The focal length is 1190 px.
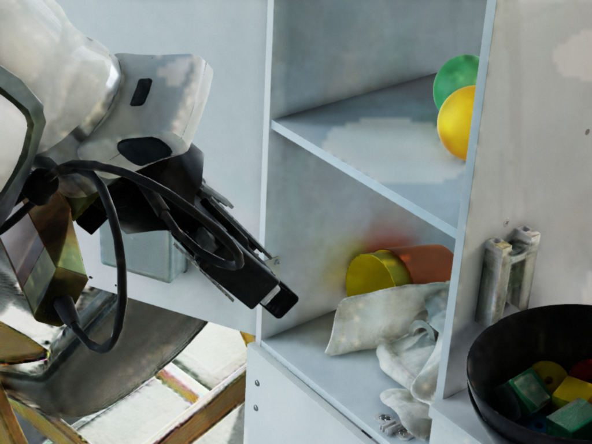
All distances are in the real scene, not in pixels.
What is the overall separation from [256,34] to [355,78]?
4.68 inches

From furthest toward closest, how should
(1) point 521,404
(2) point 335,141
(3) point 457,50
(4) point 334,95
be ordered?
(3) point 457,50, (4) point 334,95, (2) point 335,141, (1) point 521,404

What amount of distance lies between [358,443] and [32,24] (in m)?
0.553

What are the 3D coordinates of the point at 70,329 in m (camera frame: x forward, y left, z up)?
(2.019, 0.382, -0.183)

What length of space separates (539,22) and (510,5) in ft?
0.127

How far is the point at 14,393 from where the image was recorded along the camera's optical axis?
219.9 centimetres

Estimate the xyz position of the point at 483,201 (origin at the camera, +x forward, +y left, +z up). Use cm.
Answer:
(90.2, -14.2, 1.6)

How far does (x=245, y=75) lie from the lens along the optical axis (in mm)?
1071

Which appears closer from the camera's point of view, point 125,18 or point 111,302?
point 125,18

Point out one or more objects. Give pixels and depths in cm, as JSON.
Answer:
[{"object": "green block", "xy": [509, 396], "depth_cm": 92.6}]

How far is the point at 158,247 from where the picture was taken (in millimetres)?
1163

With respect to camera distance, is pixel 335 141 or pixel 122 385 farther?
pixel 122 385

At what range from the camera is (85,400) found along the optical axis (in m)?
2.247

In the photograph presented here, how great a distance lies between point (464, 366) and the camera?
983mm

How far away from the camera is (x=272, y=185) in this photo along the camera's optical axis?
110.7 centimetres

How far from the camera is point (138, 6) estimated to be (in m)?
1.086

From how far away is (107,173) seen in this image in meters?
0.722

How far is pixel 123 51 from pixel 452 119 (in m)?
0.326
